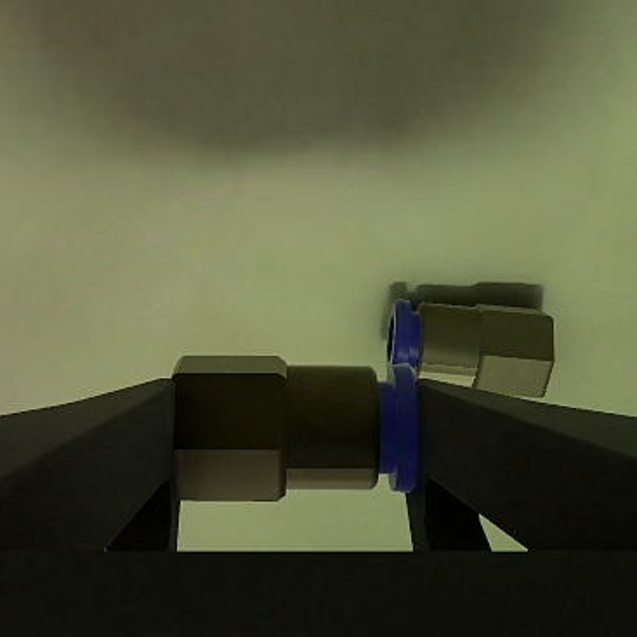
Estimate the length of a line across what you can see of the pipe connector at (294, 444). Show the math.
Actual size ≈ 1.5 cm
Edges: (294, 364), (294, 489)
Size in the image = 489 - 364 = 125 px
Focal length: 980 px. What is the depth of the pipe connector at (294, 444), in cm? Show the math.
Depth = focal length · actual size / size in the image = 980 · 1.5 / 125 = 11.8 cm
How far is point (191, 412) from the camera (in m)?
0.113
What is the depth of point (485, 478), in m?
0.085
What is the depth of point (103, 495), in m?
0.072
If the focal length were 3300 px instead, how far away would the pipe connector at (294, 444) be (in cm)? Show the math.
Depth = focal length · actual size / size in the image = 3300 · 1.5 / 125 = 39.6 cm
